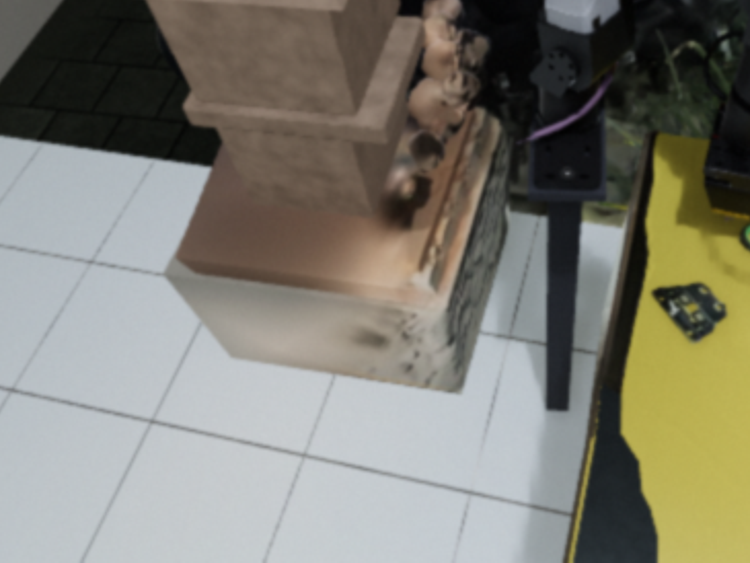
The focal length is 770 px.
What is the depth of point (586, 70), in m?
0.71
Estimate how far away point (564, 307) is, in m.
1.12
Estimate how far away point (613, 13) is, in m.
0.70
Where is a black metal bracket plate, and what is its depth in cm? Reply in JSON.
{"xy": [670, 294], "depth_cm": 71.7}
